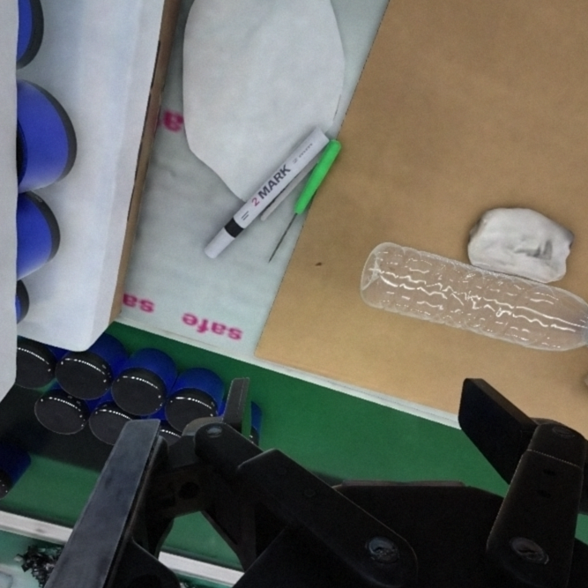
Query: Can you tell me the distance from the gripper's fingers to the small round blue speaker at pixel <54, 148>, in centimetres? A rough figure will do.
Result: Roughly 20 cm
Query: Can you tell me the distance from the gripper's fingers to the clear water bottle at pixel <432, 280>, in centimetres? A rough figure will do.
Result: Roughly 18 cm
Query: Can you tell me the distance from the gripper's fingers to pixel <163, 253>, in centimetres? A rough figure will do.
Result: Roughly 27 cm
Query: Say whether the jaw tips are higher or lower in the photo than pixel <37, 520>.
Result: Higher
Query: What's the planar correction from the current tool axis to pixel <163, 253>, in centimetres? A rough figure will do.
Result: Left by 14 cm, up by 3 cm
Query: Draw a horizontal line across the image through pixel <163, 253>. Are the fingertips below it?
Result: Yes
